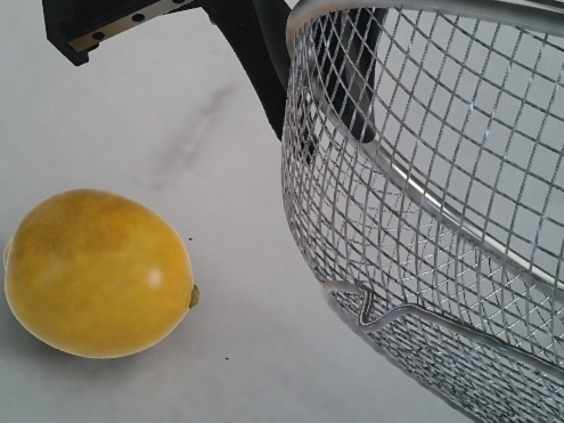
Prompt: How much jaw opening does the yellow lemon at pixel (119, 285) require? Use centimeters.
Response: 6.3 centimetres

